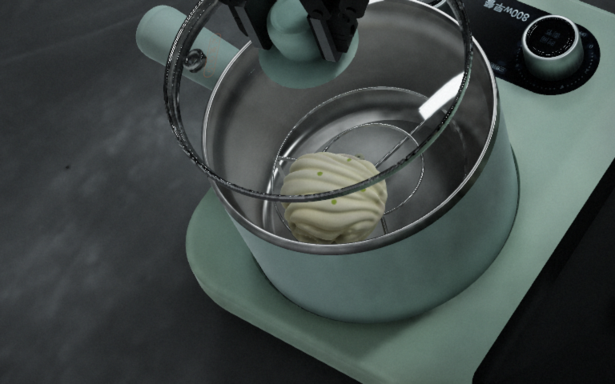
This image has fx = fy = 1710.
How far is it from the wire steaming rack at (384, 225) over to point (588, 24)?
7.1 inches
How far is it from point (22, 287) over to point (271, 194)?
11.7 inches
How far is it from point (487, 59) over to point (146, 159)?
11.1 inches
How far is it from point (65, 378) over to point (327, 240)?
8.2 inches
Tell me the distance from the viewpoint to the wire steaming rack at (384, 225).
35.9 inches
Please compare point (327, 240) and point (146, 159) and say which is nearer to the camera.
Point (327, 240)
